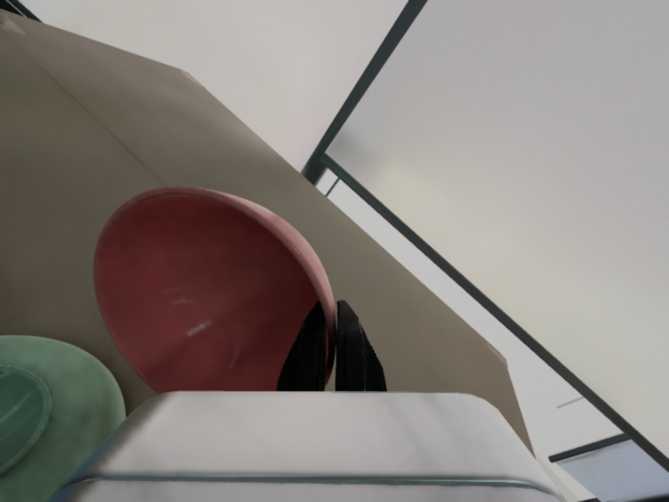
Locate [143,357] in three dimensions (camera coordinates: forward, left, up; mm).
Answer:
(158, 115, -64)

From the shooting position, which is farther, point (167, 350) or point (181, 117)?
point (181, 117)

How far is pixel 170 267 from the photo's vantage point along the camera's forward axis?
0.557 ft

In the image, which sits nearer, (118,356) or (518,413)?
(118,356)

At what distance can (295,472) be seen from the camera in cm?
1.9

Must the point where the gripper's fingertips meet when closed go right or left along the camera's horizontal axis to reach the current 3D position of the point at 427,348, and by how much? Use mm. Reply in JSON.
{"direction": "right", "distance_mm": 178}

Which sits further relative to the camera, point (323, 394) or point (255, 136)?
point (255, 136)

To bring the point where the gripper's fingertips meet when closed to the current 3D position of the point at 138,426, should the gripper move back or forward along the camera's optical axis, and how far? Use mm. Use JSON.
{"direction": "back", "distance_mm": 111}

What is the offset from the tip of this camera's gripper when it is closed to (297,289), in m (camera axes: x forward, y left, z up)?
(0.036, 0.021, 0.002)

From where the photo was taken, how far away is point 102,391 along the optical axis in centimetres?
15.9

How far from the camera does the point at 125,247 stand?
14.2 centimetres

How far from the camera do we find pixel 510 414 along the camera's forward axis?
1.664 feet

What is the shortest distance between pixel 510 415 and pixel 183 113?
0.910 m

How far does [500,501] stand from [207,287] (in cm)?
19.5

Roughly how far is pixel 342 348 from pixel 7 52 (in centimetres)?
63.7

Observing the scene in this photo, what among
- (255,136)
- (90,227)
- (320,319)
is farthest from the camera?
(255,136)

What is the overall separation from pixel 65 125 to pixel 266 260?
0.399 m

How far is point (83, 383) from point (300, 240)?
15.8cm

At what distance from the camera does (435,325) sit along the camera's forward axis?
582 millimetres

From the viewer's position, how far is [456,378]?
484 millimetres

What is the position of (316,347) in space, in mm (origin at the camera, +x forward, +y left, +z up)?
(98, 7, -36)

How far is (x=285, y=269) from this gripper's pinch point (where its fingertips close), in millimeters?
48

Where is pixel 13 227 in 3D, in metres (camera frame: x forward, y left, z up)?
(0.231, 0.282, 0.020)

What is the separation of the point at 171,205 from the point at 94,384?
123 millimetres

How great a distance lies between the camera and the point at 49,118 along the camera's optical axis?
1.115 ft

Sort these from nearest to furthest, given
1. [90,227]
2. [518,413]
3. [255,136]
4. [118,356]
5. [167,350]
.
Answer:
[167,350], [118,356], [90,227], [518,413], [255,136]

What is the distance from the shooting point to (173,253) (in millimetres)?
167
